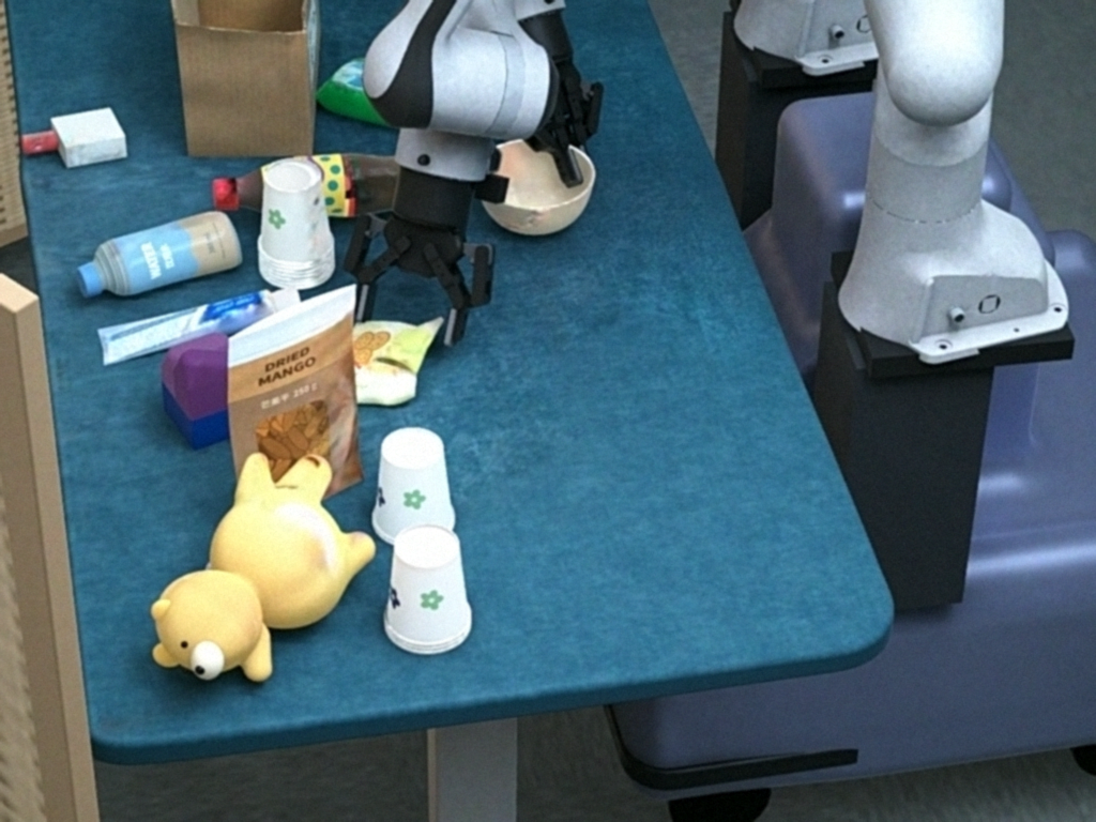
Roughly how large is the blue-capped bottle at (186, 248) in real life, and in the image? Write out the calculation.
Physical size ≈ 14.3 cm
Endpoints: (97, 272), (236, 235)
Size in the image = √((236 - 97)² + (272 - 235)²) = 144 px
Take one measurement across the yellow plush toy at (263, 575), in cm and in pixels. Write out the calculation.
Physical size ≈ 11.8 cm
Endpoints: (212, 542), (325, 615)
Size in the image = √((325 - 212)² + (615 - 542)²) = 135 px
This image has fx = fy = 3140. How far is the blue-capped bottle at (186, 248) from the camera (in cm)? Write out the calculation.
Distance = focal length · physical size / size in the image = 3140 · 14.3 / 144 = 311.8 cm
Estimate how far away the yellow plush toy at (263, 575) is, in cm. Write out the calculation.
Distance = focal length · physical size / size in the image = 3140 · 11.8 / 135 = 274.5 cm
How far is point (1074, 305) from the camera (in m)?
3.703
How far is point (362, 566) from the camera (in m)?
2.769
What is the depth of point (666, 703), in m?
3.334
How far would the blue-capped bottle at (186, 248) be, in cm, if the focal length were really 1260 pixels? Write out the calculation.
Distance = focal length · physical size / size in the image = 1260 · 14.3 / 144 = 125.1 cm
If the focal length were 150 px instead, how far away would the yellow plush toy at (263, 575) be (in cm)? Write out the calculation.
Distance = focal length · physical size / size in the image = 150 · 11.8 / 135 = 13.1 cm
